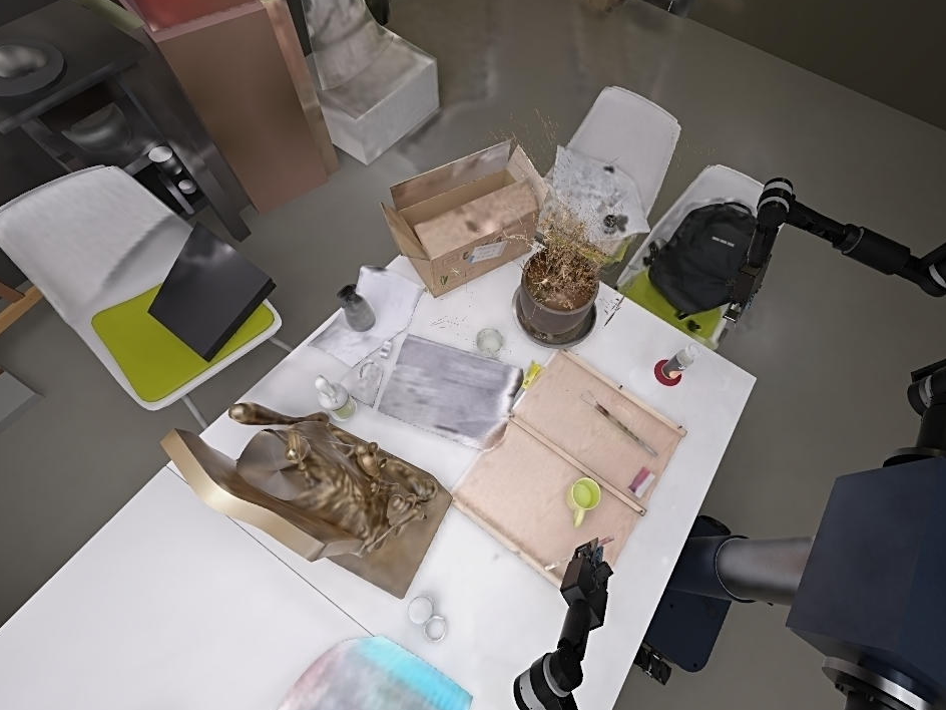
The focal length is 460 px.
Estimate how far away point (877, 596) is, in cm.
66.3
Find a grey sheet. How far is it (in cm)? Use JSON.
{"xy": [465, 385], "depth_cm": 135.5}
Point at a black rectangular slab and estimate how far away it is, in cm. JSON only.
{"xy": [197, 280], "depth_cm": 155.4}
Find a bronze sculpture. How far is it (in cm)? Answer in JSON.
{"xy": [339, 482], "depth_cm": 102.3}
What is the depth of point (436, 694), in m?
1.057
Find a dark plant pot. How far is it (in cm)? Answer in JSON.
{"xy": [553, 310], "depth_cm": 128.9}
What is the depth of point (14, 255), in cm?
135.0
